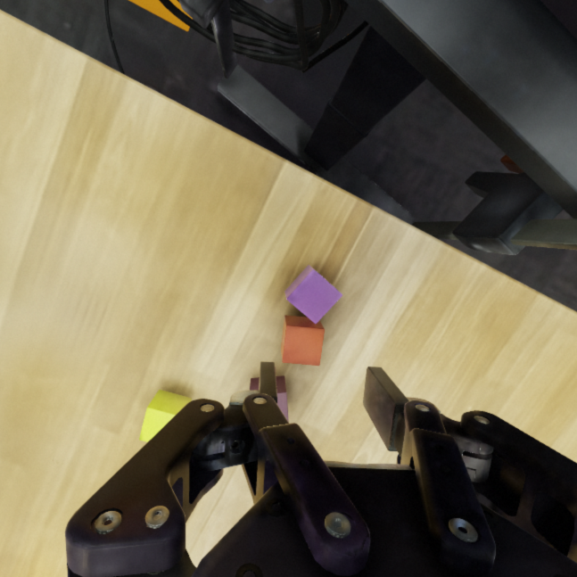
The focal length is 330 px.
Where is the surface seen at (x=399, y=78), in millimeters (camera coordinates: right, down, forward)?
(113, -218, 356)

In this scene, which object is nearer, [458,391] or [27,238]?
[27,238]

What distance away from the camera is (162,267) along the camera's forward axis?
22.4cm

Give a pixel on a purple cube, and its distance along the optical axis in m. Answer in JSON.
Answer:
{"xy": [321, 298], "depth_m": 0.209}

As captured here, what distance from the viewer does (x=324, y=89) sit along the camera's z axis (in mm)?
893

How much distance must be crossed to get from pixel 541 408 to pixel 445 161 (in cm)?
84.9

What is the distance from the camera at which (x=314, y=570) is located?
6.3 centimetres

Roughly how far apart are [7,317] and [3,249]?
0.049 m

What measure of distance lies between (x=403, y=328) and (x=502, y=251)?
88 mm

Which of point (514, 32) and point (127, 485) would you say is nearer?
point (127, 485)

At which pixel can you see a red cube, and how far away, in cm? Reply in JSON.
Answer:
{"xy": [305, 350], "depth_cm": 21.5}

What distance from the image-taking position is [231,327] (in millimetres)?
235

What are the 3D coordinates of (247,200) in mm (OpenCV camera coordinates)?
(-28, -58, 219)

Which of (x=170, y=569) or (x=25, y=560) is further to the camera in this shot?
(x=25, y=560)

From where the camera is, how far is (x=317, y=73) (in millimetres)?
884

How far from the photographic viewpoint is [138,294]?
0.741 ft

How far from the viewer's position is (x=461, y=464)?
0.088 meters

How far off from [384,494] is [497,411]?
0.742 ft

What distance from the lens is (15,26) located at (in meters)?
0.191
